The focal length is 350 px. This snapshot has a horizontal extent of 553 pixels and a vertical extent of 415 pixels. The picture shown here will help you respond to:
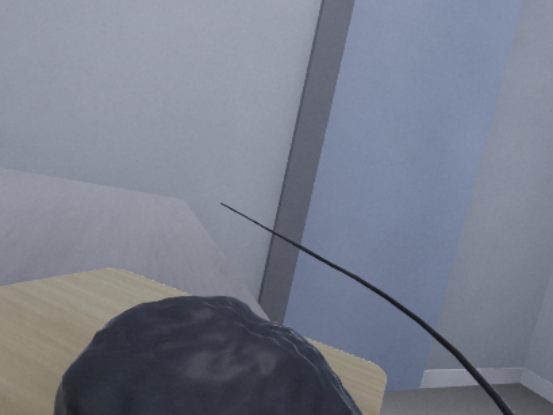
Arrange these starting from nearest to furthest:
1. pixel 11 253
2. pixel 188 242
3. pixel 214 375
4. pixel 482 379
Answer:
pixel 214 375
pixel 482 379
pixel 11 253
pixel 188 242

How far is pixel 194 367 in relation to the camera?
69mm

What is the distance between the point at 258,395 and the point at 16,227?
36.7cm

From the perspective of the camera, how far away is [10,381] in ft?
0.397

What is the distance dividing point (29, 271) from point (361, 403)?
0.758 feet

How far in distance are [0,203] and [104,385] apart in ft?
1.541

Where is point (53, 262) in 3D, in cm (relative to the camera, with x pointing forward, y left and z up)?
(27.0, 16.7, -4.2)

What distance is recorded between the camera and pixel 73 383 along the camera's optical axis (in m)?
0.071

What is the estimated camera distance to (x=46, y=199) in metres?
0.520

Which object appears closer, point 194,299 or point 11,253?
point 194,299

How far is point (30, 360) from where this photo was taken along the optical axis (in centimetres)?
13.4

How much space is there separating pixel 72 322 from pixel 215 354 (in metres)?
0.130

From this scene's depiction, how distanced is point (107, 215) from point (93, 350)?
46.0 cm

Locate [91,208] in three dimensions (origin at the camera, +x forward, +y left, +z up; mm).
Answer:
(518, 266, -3)

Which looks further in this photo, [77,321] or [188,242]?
[188,242]

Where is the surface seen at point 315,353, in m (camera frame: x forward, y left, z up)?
(0.087, -0.010, -0.037)

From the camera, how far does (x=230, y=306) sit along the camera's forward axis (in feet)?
0.294

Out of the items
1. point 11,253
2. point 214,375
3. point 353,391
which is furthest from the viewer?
point 11,253

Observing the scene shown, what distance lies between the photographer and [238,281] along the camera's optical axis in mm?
314

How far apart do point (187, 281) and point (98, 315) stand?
0.109m

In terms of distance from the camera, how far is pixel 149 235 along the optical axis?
423 mm

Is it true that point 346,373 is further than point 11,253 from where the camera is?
No

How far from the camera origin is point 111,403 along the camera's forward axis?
66mm
